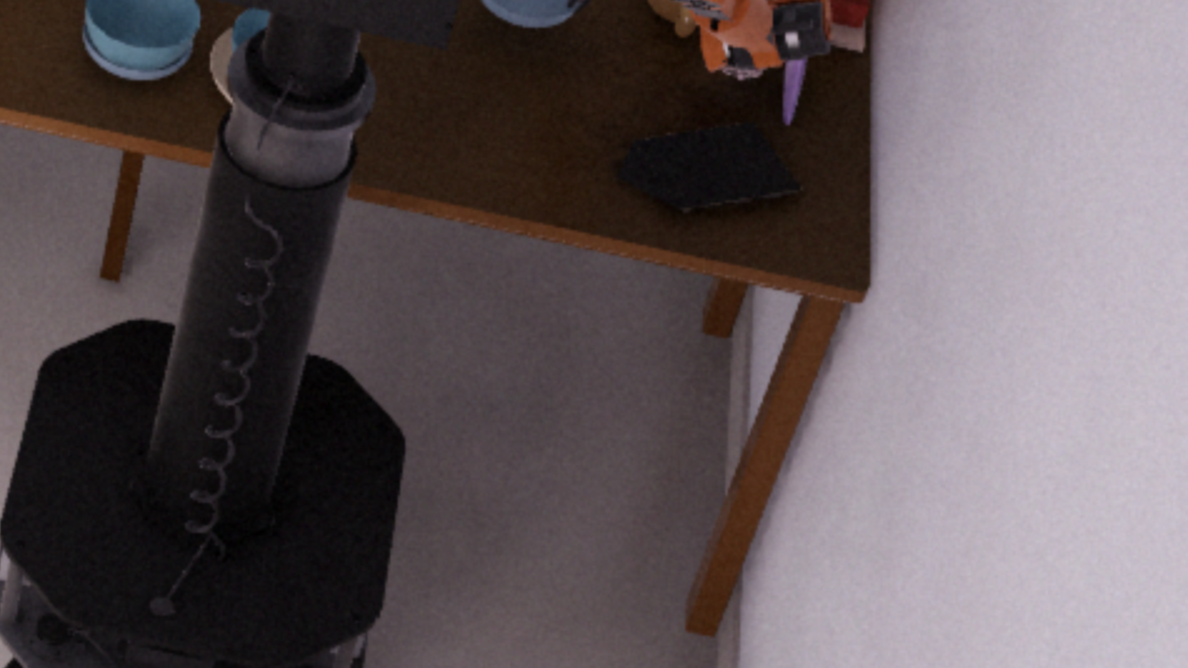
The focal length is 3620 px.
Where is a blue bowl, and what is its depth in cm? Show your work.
Location: (133, 31)
Edge pixels: (85, 21), (200, 21)
Span in the image = 200 - 85 = 115 px
True span: about 14.8 cm
Distance from the camera = focal length * true span / span in the image = 3620 * 14.8 / 115 = 465.9 cm
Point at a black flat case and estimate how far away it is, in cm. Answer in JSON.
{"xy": [699, 163], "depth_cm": 446.3}
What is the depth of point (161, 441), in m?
4.314
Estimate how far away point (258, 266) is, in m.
3.971
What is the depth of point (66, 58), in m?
4.443
